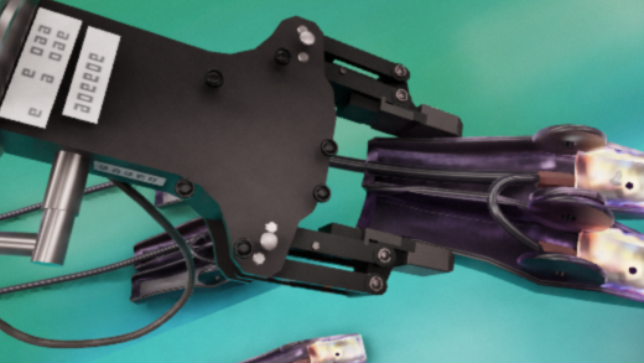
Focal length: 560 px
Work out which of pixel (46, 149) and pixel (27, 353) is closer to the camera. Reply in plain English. Pixel (46, 149) is closer.
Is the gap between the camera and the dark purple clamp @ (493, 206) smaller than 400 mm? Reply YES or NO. YES
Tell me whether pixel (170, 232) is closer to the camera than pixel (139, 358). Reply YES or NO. YES
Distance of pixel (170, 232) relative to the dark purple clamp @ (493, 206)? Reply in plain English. 117 mm or so.
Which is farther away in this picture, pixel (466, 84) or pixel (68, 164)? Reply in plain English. Probably pixel (466, 84).
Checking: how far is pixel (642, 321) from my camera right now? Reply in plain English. It's 359 mm away.
